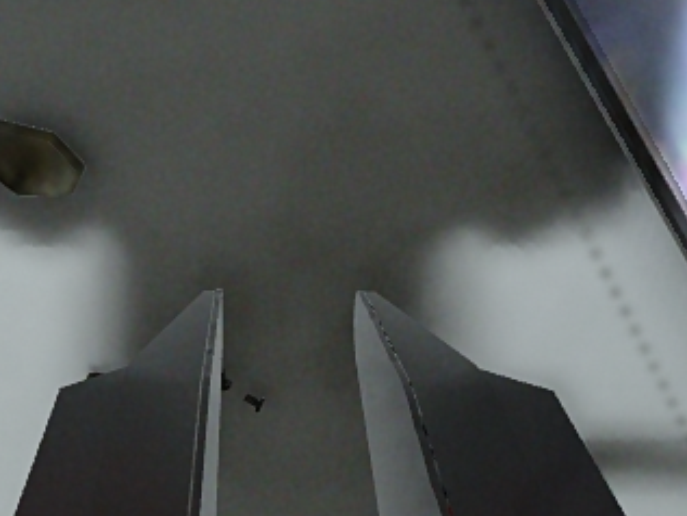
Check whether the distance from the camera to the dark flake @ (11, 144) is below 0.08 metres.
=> No
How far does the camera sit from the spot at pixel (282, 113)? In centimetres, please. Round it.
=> It's about 13 centimetres away.
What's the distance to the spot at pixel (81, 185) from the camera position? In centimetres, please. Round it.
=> 13 centimetres or so.
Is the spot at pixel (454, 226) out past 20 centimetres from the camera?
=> No
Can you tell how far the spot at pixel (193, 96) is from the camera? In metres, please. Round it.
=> About 0.12 metres.
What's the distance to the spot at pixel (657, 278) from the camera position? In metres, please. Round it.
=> 0.14 metres from the camera.
